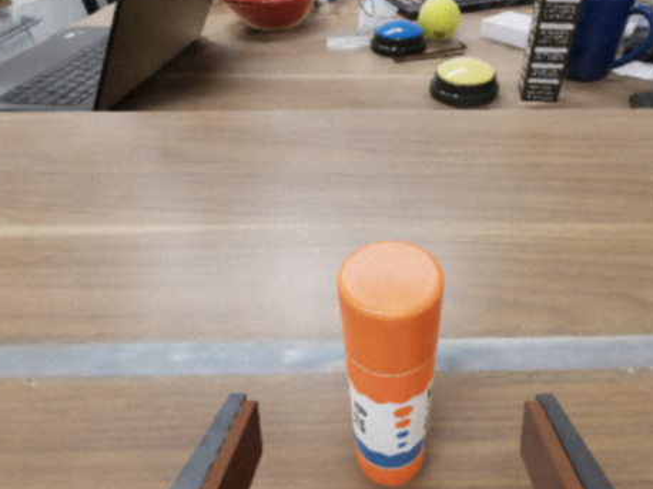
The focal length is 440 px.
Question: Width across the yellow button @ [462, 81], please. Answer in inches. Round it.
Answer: ~3 inches

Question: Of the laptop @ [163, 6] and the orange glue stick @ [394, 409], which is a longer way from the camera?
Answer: the laptop

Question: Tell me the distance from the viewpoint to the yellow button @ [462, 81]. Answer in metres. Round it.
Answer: ~0.52 metres

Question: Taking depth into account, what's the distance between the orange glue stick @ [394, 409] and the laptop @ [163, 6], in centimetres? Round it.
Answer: ~58 centimetres

